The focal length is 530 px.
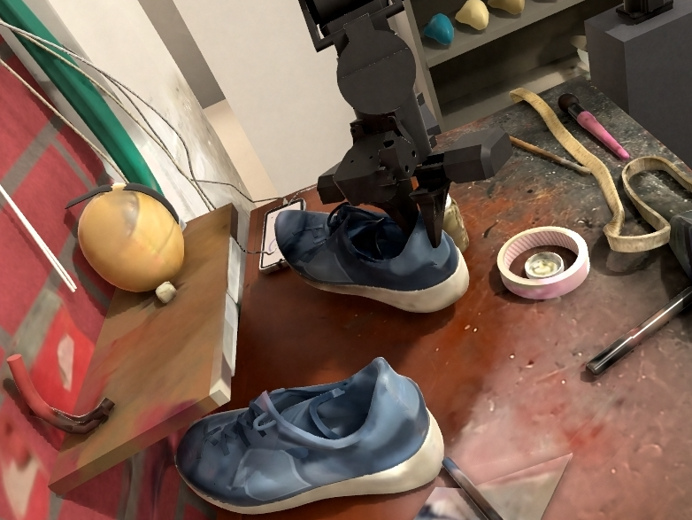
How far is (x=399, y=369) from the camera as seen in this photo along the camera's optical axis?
58.9 centimetres

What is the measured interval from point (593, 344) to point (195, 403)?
37.7 cm

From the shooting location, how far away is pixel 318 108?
205.4cm

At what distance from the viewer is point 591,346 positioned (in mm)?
520

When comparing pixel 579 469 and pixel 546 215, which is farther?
pixel 546 215

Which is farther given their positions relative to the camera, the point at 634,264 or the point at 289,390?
the point at 634,264

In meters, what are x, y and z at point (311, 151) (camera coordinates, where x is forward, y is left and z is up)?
(2.161, 0.147, 0.443)

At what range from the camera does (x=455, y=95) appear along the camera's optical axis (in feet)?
6.83

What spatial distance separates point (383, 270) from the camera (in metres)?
0.57

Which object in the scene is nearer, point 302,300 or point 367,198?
point 367,198

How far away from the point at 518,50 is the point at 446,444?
6.106ft

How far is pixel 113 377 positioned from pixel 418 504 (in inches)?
11.82

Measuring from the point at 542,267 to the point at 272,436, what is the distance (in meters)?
0.36

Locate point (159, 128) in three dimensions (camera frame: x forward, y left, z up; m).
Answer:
(0.733, 0.265, 0.186)

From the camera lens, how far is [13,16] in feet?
1.71

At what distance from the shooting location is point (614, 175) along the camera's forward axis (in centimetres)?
67.9

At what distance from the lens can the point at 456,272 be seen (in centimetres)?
56.8
